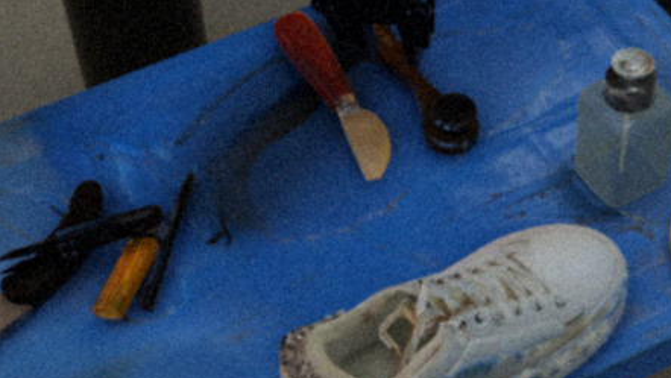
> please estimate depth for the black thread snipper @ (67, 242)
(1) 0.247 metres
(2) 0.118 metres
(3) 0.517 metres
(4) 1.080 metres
(4)
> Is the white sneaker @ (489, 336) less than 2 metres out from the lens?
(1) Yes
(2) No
(1)
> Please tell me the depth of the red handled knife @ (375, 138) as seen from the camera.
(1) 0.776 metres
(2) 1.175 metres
(2)
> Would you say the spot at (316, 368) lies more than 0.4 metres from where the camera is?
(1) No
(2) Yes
(2)
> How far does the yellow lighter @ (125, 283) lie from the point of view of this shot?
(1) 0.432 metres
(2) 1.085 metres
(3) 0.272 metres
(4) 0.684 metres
(2)
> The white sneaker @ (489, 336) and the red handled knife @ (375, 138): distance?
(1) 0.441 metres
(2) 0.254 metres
(2)
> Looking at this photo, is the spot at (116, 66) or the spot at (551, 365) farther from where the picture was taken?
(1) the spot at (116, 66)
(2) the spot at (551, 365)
(1)
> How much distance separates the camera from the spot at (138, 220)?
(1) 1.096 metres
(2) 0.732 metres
(1)
